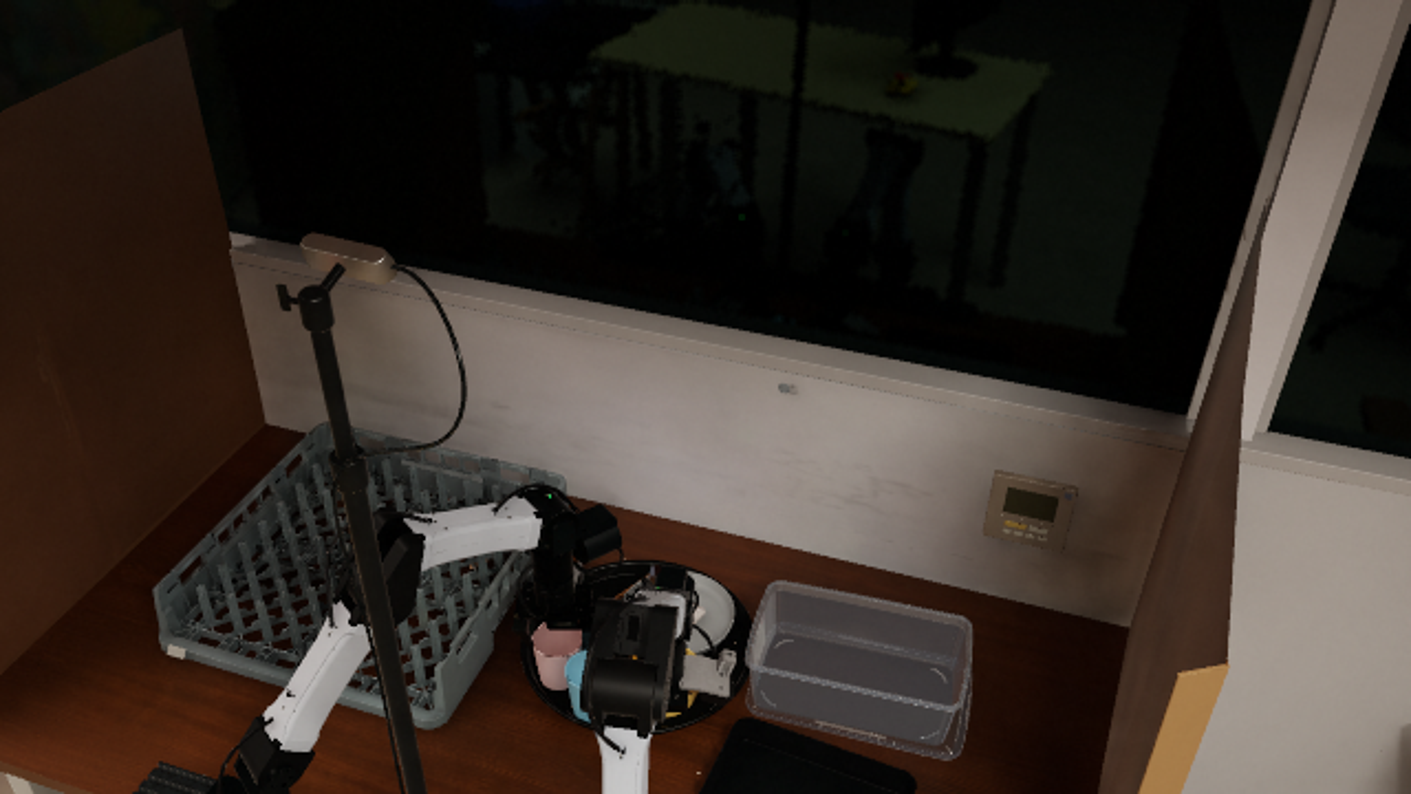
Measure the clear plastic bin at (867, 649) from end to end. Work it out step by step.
Real span: about 32.4 cm
Endpoints: (750, 639), (967, 685)
Span in pixels = sqrt((967 - 750)^2 + (685 - 639)^2) = 222 px
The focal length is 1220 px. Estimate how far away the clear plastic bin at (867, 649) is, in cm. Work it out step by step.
Distance = focal length * real span / span in pixels = 1220 * 32.4 / 222 = 178.1 cm
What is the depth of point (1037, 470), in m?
1.857
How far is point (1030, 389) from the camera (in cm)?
183.8
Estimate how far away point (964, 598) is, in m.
2.013
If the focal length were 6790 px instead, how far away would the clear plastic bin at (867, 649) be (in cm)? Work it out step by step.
Distance = focal length * real span / span in pixels = 6790 * 32.4 / 222 = 991.0 cm
